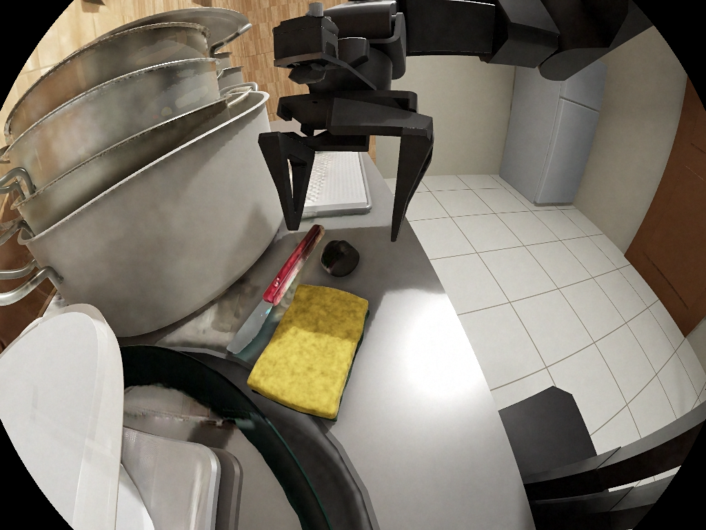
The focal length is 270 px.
How far away does the dark oval disc at pixel <336, 262> sit from the point where this was shot? Roughly is fine. 0.25m
which is deeper the spot at <254, 330> or the red handled utensil at pixel <287, 270> the red handled utensil at pixel <287, 270>
Give me the depth of the spot at <240, 16>. Roughly is fine. 0.20m
Is the distance from the camera to the spot at <294, 48> greater than the distance to the spot at <358, 475>? no
Depth to the spot at <309, 186>, please. Roughly is fine. 0.39m
How much distance separates the camera from the spot at <144, 244>? Roughly is fine. 0.16m
